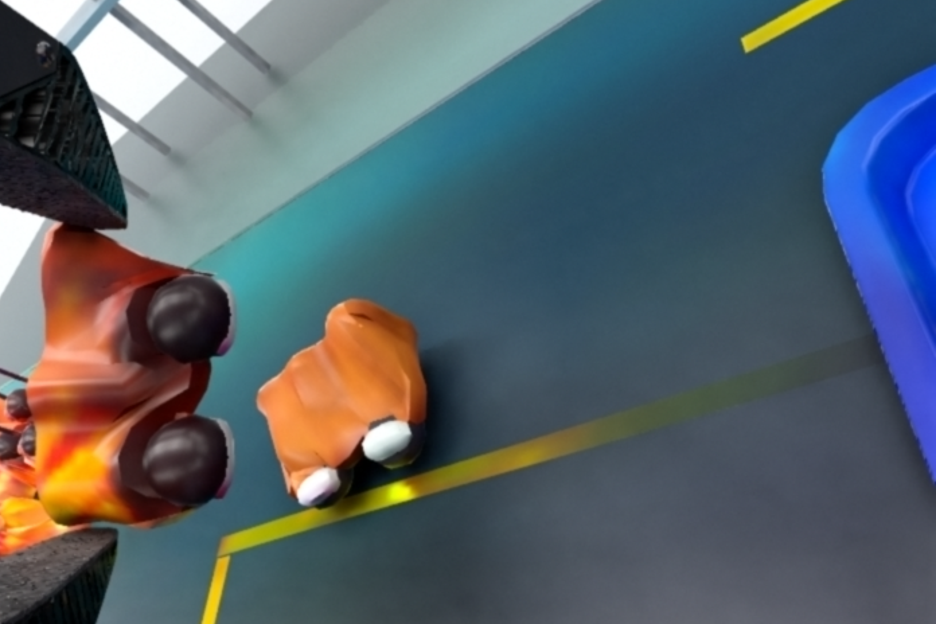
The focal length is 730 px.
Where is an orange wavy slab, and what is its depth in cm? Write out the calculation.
Position in the image: (158, 455)
Opposite edges: (128, 525), (133, 250)
Size in pixels = √((133 - 128)² + (525 - 250)²) = 275 px
Physical size ≈ 6.4 cm
Depth = focal length × physical size / size in pixels = 730 × 6.4 / 275 = 17.0 cm
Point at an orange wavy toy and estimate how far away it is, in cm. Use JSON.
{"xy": [30, 436], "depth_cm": 38.5}
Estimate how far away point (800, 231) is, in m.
0.185
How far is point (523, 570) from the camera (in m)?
0.188
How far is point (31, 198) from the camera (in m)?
0.157
